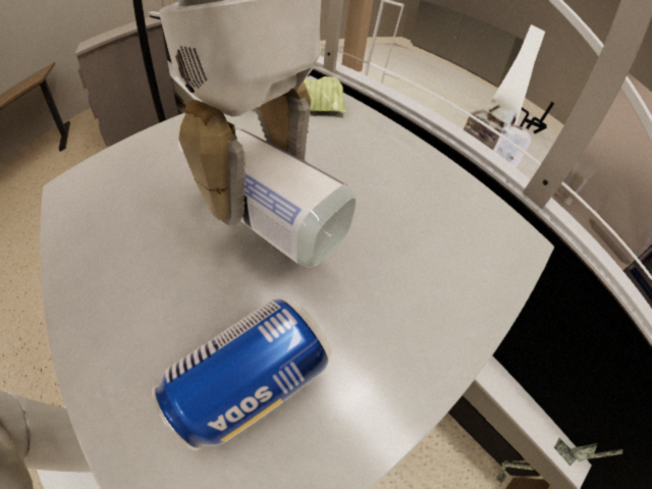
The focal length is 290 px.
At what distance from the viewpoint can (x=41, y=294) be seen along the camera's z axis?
1.026 metres

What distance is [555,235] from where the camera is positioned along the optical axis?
40.5 cm

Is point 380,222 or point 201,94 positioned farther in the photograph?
point 380,222

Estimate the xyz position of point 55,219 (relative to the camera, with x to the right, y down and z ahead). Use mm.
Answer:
(-389, -36, 287)

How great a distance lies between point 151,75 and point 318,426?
1.465 m

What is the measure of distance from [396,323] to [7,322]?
2.013 meters

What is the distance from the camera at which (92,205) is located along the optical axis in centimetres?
30.7

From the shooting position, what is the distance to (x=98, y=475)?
5.31 inches

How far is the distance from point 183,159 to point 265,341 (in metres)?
0.317

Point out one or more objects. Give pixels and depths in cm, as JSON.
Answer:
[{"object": "clear plastic bottle", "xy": [280, 209], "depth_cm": 19.0}, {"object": "blue soda can", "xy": [199, 405], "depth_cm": 14.2}]

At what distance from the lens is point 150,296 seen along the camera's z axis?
245 millimetres

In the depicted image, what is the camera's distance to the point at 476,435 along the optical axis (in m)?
0.852

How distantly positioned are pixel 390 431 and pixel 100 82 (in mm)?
2168

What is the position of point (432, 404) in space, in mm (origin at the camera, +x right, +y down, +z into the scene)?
(91, 137, 210)

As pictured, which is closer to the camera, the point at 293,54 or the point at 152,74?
the point at 293,54

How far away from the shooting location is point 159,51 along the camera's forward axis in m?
1.385

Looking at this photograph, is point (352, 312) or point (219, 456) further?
point (352, 312)

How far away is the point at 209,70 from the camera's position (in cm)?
11.7
